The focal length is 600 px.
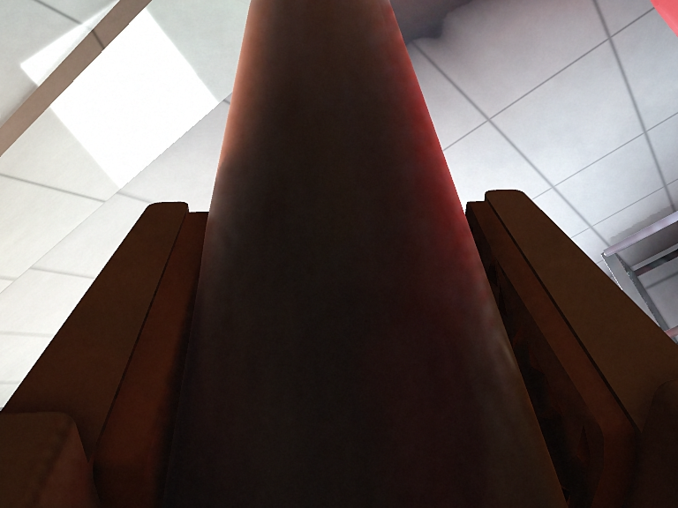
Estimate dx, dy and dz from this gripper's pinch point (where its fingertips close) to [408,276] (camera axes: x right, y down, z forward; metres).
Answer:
(0.005, 0.002, -0.025)

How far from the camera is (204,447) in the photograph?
3.7 cm

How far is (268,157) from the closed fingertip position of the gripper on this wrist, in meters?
0.017

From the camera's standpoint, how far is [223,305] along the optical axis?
45 millimetres

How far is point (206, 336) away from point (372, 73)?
3.5cm

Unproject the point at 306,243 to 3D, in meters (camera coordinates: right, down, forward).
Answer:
(-0.002, -0.001, 0.045)

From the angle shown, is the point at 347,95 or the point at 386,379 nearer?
the point at 386,379

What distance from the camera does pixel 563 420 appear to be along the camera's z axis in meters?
0.041

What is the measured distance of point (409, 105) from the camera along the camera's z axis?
0.064m

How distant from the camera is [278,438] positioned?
35mm

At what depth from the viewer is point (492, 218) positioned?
0.203 feet

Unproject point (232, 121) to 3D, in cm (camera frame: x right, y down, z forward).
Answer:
(-1.2, -1.5, 6.7)

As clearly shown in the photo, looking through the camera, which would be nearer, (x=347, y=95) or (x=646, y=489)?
(x=646, y=489)

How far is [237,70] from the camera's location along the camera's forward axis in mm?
78

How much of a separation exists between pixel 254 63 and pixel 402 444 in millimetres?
52

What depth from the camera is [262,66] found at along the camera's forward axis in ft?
0.227

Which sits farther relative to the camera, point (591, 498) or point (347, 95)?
point (347, 95)

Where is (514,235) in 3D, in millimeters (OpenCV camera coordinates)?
(17, -2, 57)

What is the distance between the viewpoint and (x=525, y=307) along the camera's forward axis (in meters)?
0.049

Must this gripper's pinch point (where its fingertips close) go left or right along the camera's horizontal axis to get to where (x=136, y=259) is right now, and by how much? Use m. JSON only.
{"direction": "left", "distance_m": 0.018}
